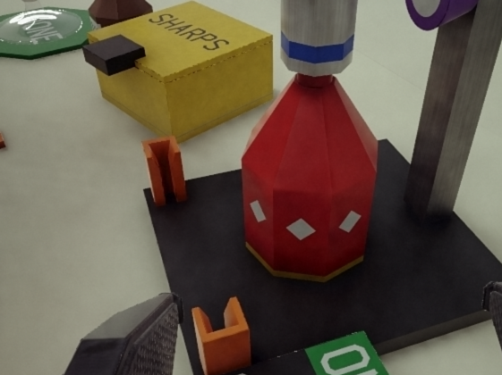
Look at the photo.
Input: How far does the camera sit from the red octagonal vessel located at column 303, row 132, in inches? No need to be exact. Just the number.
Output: 8
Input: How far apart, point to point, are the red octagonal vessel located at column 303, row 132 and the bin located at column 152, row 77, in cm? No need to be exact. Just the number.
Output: 14
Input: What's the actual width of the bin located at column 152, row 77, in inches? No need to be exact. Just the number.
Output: 5
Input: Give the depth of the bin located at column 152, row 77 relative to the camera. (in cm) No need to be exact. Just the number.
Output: 30
